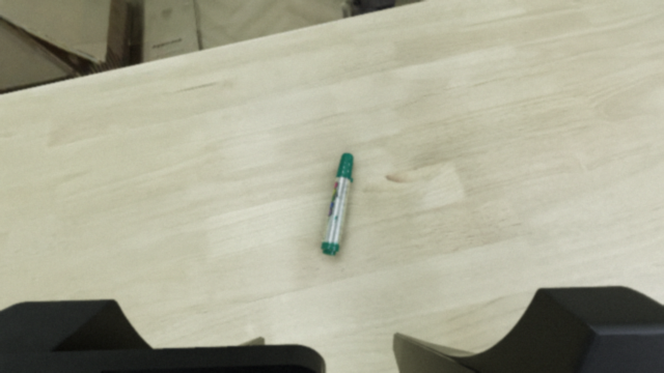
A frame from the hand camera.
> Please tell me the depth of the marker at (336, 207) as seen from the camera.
The camera is 26.5 cm from the marker at (336, 207).
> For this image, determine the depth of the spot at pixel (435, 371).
It's about 9.0 cm away.
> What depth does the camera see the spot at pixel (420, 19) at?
It's about 37.7 cm away.
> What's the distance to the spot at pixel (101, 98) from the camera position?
About 36.0 cm from the camera.
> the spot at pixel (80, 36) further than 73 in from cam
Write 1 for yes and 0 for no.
0
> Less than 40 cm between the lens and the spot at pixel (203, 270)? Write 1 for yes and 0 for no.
1
